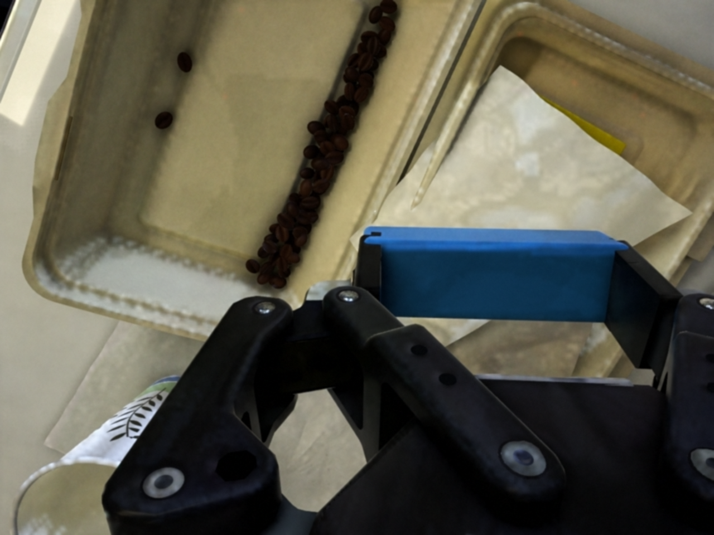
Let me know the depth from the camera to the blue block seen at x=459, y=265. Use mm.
~150 mm.
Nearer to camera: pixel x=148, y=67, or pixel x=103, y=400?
Pixel x=148, y=67.
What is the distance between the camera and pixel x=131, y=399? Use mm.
~359 mm.
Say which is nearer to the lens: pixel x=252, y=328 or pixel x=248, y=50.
Pixel x=252, y=328.
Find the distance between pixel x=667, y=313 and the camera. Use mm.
~122 mm.
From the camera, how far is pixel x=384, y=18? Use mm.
~284 mm.
